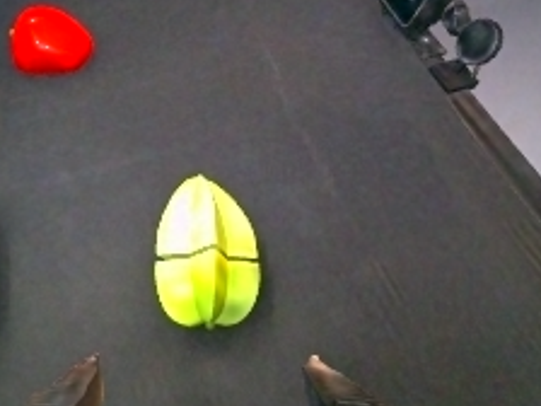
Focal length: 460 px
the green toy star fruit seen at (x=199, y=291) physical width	3.2 cm.
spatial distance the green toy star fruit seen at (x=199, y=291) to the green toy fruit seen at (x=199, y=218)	3.5 cm.
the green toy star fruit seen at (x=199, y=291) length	4.9 cm.
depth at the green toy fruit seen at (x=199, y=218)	21.8 cm.
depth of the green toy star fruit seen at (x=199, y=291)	20.3 cm.
